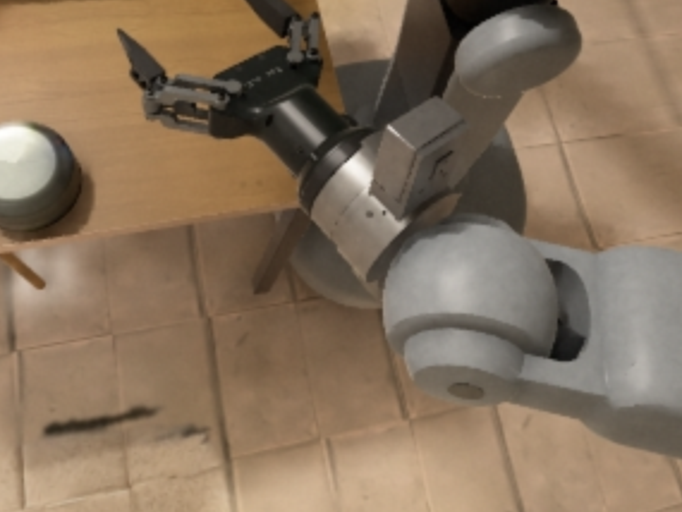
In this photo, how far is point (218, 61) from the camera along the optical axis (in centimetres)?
82.2

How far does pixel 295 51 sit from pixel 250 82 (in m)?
0.040

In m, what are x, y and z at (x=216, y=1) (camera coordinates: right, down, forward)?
(-0.174, -0.351, 0.843)

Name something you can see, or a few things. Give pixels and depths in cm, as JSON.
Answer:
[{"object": "round metal container", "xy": [44, 175], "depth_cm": 67.5}]

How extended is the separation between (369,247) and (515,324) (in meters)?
0.086

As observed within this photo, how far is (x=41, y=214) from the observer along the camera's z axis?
687 millimetres

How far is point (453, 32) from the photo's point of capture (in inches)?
30.18

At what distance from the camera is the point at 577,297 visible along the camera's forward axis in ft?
1.245

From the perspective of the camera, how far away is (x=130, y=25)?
80.6 centimetres

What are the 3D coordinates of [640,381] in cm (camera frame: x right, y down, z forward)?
(14.2, 5.8, 33.5)

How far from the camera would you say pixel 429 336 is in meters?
0.344

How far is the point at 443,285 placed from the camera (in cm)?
33.5

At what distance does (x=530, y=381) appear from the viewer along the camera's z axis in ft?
1.125
